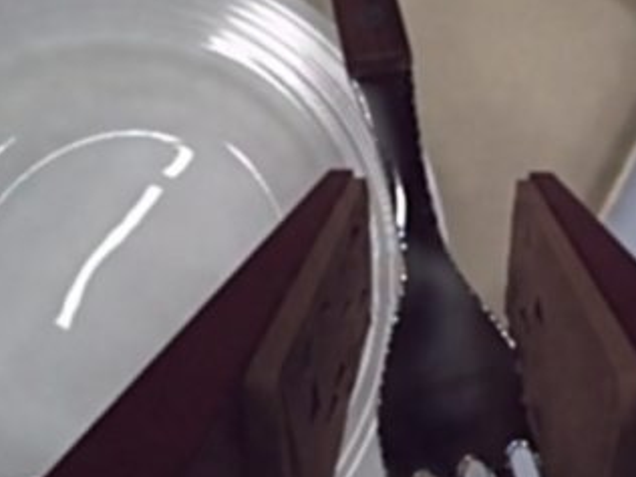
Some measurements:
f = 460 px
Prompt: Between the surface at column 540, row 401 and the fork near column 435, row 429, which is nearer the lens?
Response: The surface at column 540, row 401.

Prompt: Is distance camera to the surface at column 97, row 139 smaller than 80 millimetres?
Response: Nope.

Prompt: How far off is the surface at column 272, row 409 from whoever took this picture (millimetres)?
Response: 31 millimetres.

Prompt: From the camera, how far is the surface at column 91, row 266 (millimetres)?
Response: 180 millimetres.

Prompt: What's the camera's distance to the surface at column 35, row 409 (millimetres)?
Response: 182 millimetres.

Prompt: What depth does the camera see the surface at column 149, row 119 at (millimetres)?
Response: 181 millimetres.

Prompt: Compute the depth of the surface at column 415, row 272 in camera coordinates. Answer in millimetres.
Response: 70 millimetres.

